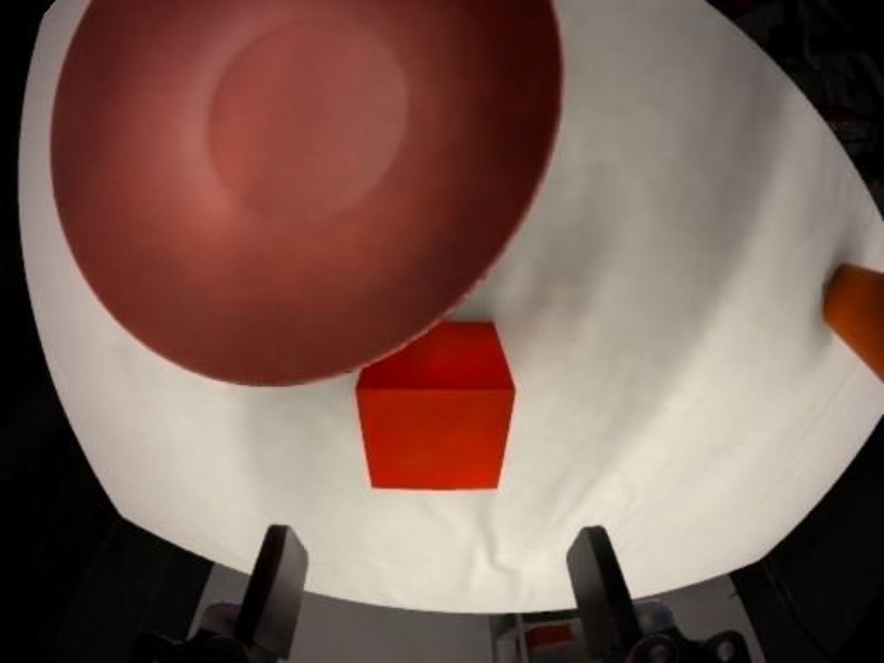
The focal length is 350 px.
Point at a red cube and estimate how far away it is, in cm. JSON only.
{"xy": [458, 387], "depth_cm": 11.5}
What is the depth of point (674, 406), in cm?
19.1
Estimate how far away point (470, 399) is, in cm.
11.6
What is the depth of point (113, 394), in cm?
18.5
